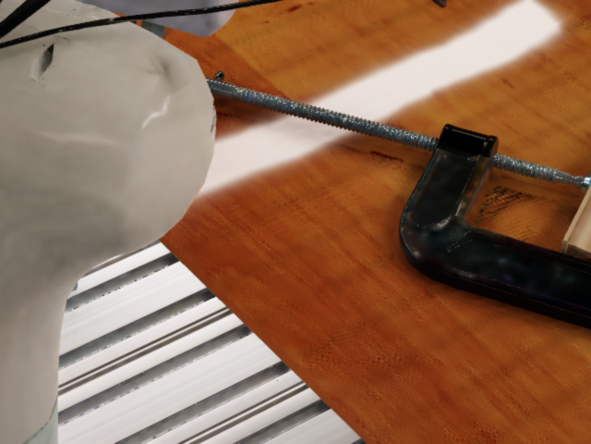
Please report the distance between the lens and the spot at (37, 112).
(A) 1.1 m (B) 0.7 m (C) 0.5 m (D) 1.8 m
A

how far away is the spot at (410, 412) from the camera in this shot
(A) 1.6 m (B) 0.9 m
A

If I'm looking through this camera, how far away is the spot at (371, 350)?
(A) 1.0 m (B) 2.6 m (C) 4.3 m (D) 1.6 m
D

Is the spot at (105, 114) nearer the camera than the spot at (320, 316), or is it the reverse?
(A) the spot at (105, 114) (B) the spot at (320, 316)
A

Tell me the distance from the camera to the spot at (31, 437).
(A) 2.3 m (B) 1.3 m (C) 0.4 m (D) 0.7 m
B

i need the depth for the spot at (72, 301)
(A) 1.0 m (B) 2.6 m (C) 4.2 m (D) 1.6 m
D

